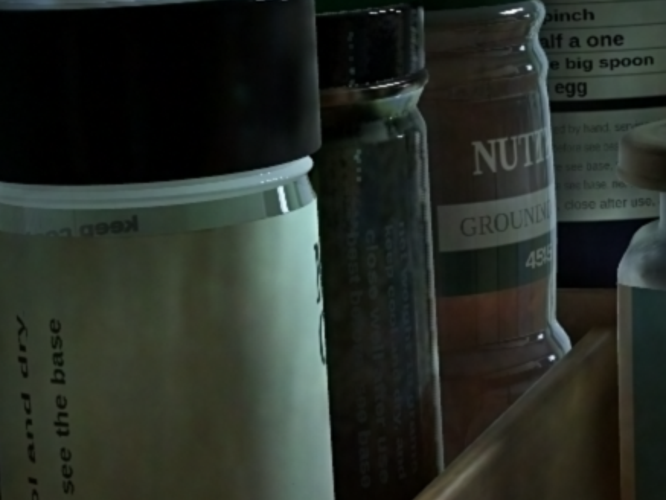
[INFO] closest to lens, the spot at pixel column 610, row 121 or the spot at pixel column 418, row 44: The spot at pixel column 418, row 44.
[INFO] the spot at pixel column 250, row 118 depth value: 31 cm.
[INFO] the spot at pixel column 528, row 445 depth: 38 cm.
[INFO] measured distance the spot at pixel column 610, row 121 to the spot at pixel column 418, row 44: 8 cm.
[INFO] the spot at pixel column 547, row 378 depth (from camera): 40 cm.
